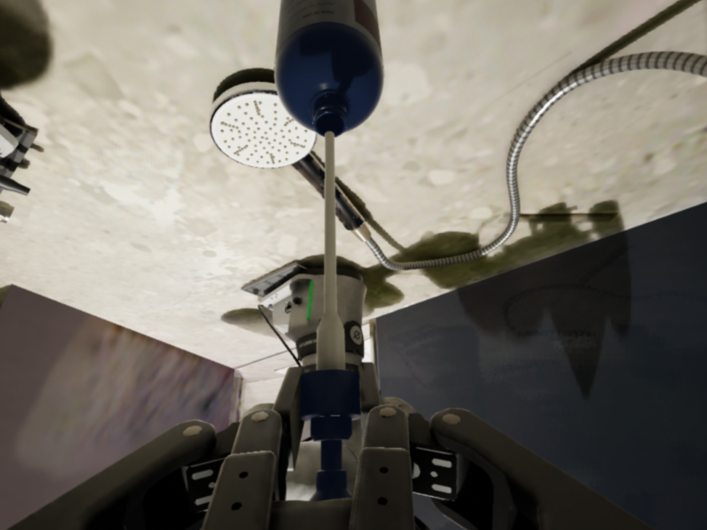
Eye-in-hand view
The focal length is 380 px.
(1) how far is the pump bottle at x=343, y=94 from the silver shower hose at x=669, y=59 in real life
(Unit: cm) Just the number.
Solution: 28.9
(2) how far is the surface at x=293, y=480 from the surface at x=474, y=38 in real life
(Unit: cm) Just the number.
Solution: 55.4
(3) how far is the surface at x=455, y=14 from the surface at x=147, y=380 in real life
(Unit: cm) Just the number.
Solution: 107.4
